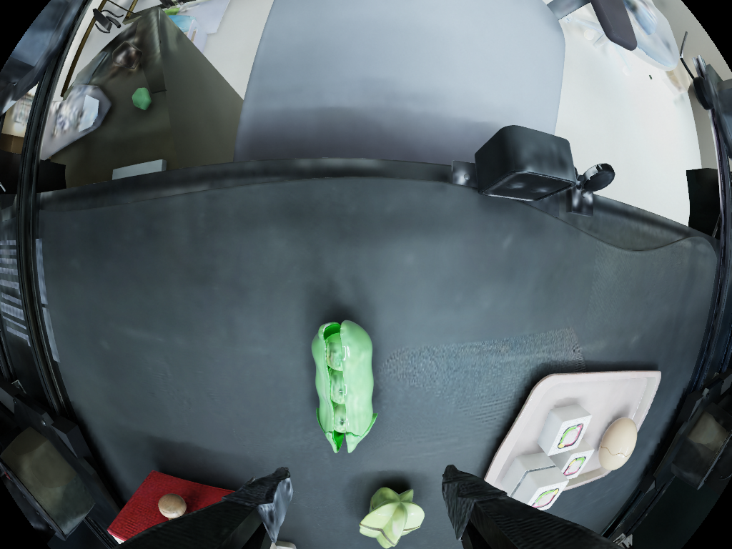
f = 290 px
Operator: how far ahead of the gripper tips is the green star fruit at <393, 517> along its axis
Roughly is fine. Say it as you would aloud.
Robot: Five centimetres.
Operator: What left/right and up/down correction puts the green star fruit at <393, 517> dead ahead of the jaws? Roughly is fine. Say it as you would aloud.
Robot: Two centimetres to the right, eleven centimetres down.
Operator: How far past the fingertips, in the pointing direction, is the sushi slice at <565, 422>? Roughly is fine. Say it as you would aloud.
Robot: Seven centimetres.
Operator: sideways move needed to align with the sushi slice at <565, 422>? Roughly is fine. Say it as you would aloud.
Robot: Sixteen centimetres to the right.
